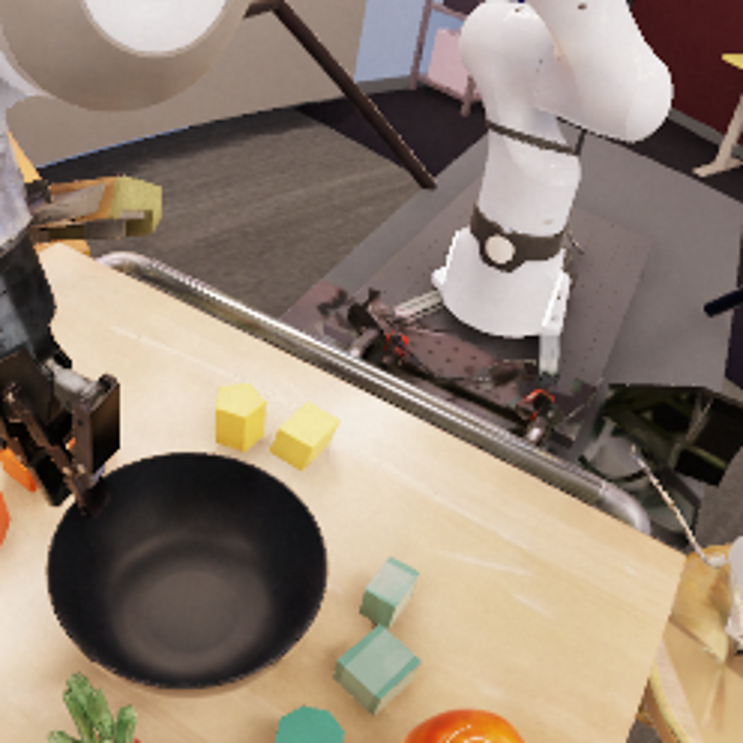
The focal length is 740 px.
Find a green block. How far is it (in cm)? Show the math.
Location: (387, 582)
Endpoints: (370, 619), (407, 564)
Size in pixels = √((407 - 370)² + (619 - 564)²) = 66 px
True size ≈ 4.5 cm
Distance = focal length · true size / size in pixels = 740 · 4.5 / 66 = 50.5 cm
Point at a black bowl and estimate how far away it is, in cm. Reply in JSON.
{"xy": [127, 585], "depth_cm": 46.8}
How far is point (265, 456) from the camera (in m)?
0.575
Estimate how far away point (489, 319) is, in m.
0.900
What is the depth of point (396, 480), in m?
0.580
